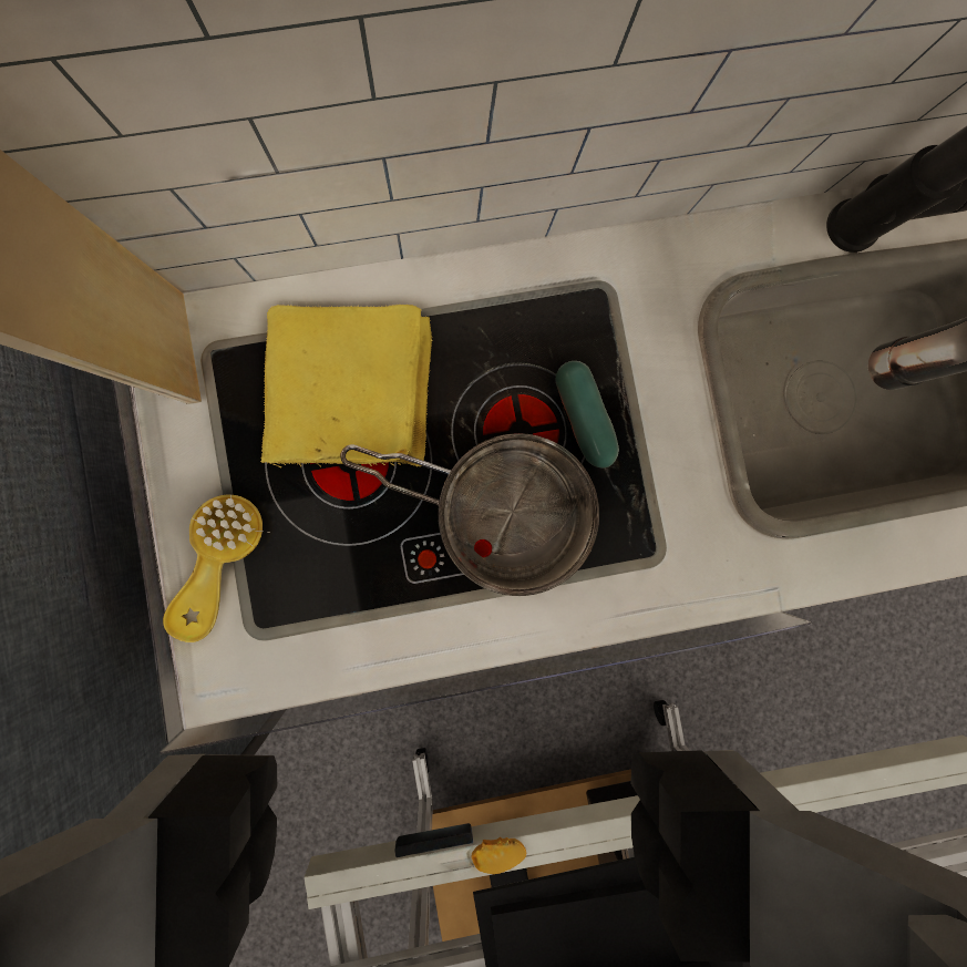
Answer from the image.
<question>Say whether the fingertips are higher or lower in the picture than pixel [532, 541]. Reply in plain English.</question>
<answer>In the picture, the fingertips appear lower than pixel [532, 541].</answer>
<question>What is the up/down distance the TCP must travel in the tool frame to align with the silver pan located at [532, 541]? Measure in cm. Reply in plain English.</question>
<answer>Estimate: 0.7 cm up.</answer>
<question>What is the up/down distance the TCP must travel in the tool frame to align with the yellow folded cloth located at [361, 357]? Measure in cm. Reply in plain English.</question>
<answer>Estimate: 12.5 cm up.</answer>
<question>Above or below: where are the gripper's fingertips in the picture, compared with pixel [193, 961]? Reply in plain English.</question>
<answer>In the picture, the gripper's fingertips are above pixel [193, 961].</answer>
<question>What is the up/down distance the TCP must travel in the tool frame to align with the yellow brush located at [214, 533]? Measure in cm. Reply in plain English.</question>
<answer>Estimate: 1.5 cm up.</answer>
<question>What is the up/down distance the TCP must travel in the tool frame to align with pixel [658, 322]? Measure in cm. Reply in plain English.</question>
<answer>Estimate: 15.3 cm up.</answer>
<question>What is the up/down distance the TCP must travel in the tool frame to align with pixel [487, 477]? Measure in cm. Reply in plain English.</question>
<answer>Estimate: 4.8 cm up.</answer>
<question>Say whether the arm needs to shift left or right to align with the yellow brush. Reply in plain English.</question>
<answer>Looks like left.</answer>
